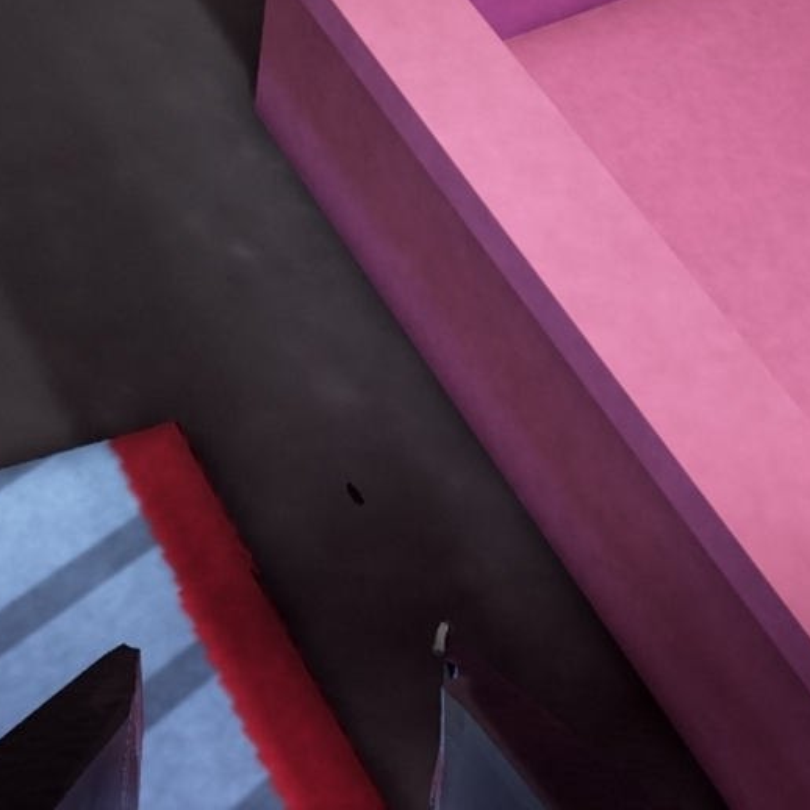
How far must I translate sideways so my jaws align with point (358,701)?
Right by 12 mm
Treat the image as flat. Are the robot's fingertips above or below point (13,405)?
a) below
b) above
a)
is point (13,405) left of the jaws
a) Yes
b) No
a)
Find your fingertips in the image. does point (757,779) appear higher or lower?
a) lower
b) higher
a)
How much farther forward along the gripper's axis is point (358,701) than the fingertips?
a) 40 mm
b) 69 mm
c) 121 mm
b)
